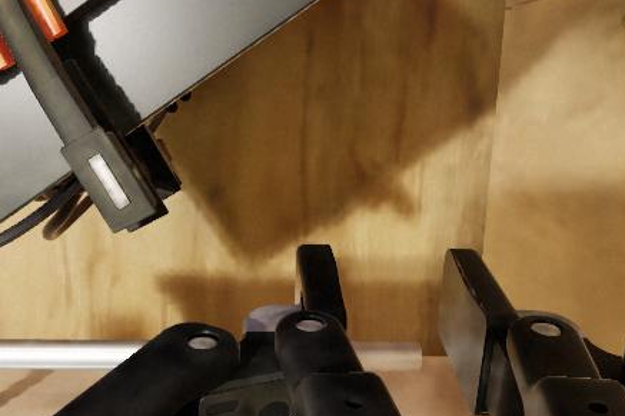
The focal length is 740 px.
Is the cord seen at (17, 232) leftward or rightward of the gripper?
left

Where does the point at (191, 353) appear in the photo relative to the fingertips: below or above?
below

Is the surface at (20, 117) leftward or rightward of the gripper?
left

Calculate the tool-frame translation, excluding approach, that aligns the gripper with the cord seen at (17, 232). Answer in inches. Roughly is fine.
left 5; down 1

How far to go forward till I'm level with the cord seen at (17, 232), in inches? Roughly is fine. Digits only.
4

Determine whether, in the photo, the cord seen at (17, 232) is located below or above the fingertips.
above

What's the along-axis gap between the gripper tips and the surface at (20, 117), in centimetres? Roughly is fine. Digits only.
12

